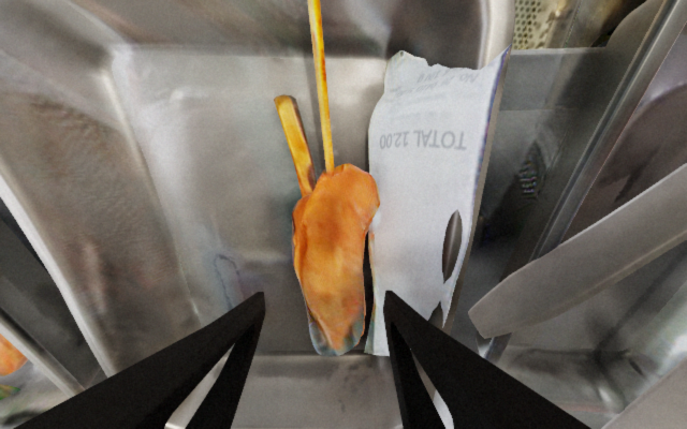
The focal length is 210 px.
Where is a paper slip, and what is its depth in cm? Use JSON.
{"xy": [438, 141], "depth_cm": 8.4}
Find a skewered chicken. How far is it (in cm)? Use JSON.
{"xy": [345, 220], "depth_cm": 11.7}
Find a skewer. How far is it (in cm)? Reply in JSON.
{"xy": [315, 13], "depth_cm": 6.9}
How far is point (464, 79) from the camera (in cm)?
7.4
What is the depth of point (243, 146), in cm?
12.2
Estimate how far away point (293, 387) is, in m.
0.170
